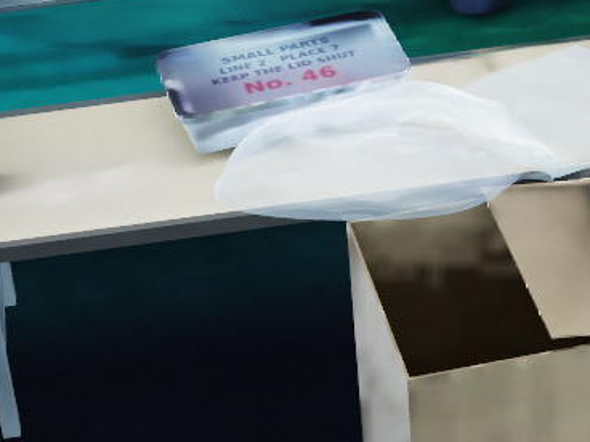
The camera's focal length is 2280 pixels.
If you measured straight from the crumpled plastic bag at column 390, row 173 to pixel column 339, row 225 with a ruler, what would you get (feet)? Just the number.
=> 4.2
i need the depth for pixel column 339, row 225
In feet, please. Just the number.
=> 16.6
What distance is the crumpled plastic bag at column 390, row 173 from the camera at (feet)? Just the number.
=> 12.4
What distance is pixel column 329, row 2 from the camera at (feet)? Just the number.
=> 14.5
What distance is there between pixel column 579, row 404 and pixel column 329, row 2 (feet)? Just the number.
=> 3.8
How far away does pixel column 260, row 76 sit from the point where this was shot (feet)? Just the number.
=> 13.2
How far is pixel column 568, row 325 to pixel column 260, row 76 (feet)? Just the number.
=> 2.6
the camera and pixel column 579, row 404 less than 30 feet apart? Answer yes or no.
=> yes
